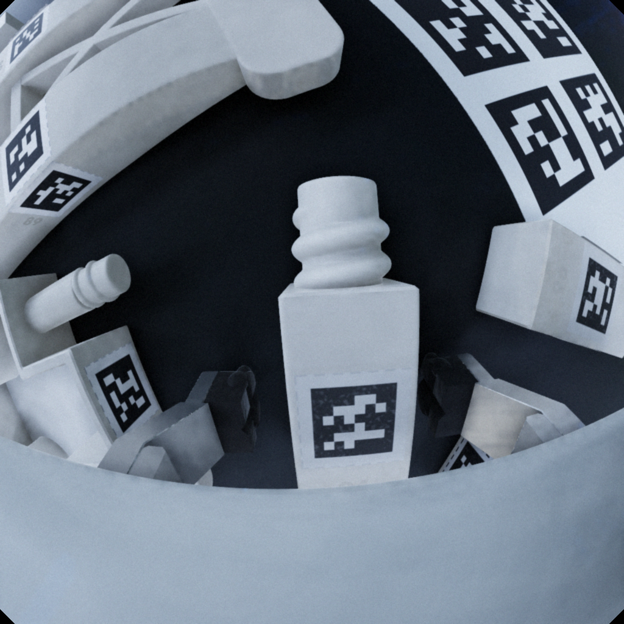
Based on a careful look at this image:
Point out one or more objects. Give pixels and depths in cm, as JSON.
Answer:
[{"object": "white block", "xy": [337, 345], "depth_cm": 6.2}]

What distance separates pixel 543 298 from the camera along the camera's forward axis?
2.37 inches

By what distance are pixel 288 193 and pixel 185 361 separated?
0.213 ft

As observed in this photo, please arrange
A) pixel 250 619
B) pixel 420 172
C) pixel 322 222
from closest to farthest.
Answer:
pixel 250 619 < pixel 322 222 < pixel 420 172

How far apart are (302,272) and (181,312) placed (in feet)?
0.156

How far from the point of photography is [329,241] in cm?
6.1

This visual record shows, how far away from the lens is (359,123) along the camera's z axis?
81 mm

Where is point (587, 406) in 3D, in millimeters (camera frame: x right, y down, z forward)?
(142, 49, 101)

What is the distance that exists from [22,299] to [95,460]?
0.060 metres

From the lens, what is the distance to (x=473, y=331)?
93 millimetres

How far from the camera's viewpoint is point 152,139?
75mm

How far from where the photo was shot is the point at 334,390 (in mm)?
63

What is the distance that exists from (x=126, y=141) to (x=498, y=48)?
0.148 meters

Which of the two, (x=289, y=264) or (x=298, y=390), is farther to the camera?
(x=289, y=264)

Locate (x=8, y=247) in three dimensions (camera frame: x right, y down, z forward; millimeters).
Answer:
(-117, -25, 70)

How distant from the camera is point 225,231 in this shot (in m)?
0.087

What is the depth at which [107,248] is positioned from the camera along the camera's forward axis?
0.087 meters

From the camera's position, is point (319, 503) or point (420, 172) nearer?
point (319, 503)
